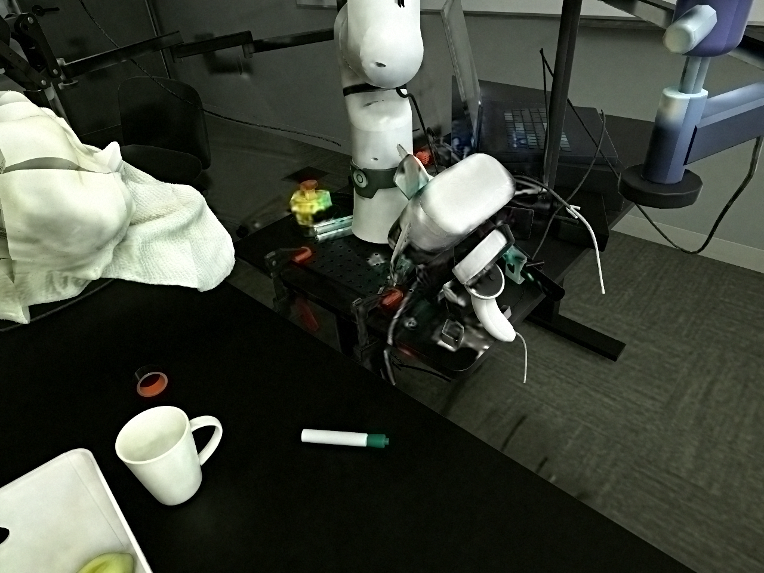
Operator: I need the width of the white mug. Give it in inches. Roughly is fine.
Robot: 4 in
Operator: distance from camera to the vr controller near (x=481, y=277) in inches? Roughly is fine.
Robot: 28 in
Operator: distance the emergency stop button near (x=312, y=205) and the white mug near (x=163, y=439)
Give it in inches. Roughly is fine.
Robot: 22 in
